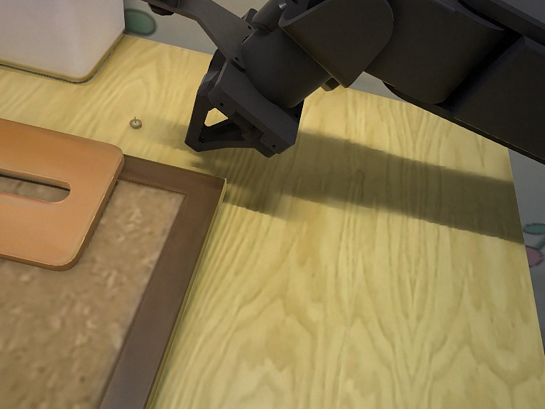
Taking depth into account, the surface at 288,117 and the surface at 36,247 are 7.6 inches apart.
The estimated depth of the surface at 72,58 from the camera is 17.2 inches.
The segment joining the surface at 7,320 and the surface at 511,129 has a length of 13.5 inches.
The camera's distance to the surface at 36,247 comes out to 12.5 inches.
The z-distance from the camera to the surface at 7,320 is 11.5 inches.
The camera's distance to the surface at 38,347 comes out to 11.2 inches.
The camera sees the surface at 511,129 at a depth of 11.8 inches.
